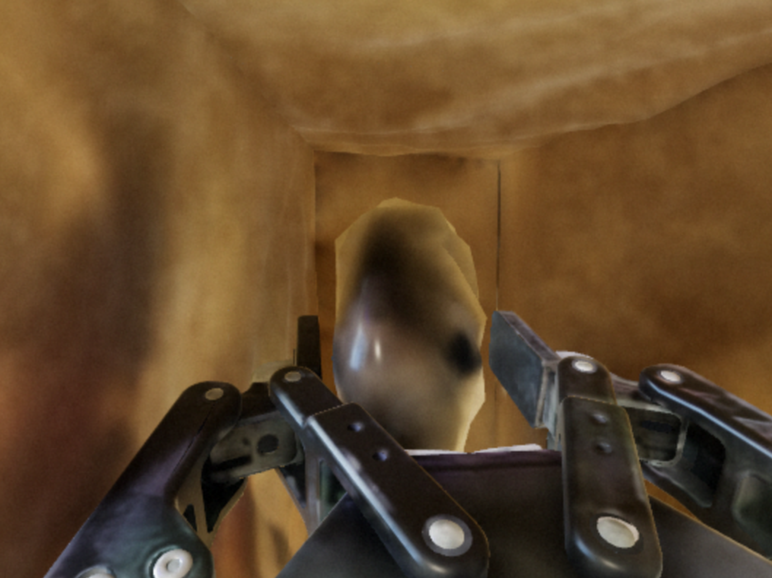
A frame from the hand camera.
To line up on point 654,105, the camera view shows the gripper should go up.
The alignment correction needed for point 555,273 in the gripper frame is 12.5 centimetres to the right and 2.7 centimetres down.
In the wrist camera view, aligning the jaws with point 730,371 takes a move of 13.3 centimetres to the right and 2.4 centimetres down.
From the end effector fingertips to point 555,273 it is 18.5 centimetres.
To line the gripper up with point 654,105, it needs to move 9.7 centimetres to the right.
